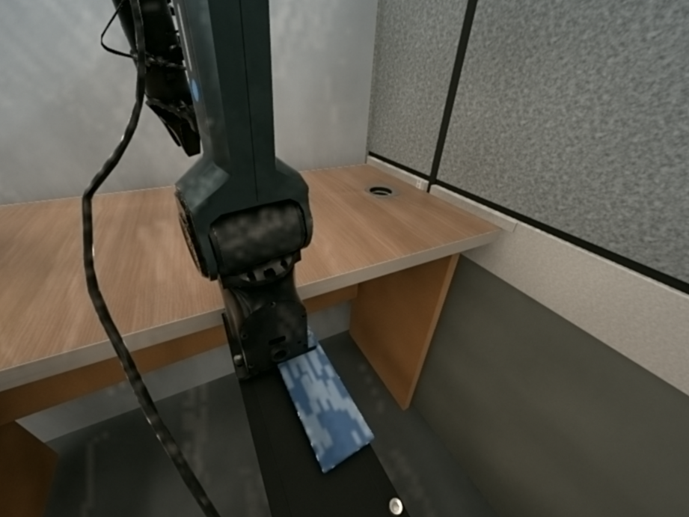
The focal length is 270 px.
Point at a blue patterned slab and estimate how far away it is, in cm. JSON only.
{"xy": [329, 421], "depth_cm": 22.6}
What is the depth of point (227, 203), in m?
0.187
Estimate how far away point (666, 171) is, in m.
0.327
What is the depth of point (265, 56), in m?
0.150
